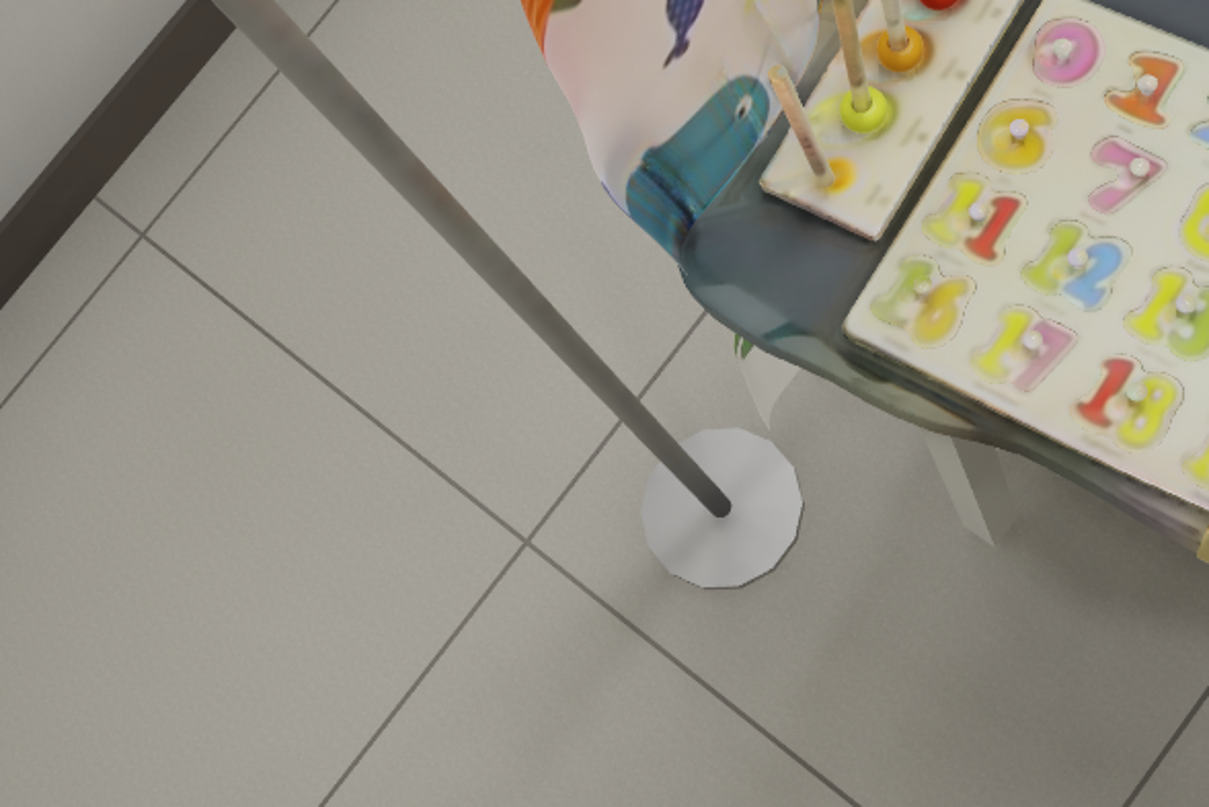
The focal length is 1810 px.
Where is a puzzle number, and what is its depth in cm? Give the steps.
Position in the image: (1117, 407)
Edges: (1094, 386), (1169, 424)
Size in pixels = √((1169 - 1094)² + (424 - 386)²) = 84 px
True size ≈ 4.3 cm
Distance from the camera = focal length · true size / size in pixels = 1810 · 4.3 / 84 = 92.7 cm
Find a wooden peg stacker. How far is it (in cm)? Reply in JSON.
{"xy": [893, 152], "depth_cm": 101.6}
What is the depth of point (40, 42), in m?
1.899
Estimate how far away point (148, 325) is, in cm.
199.7
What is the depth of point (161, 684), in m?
1.850
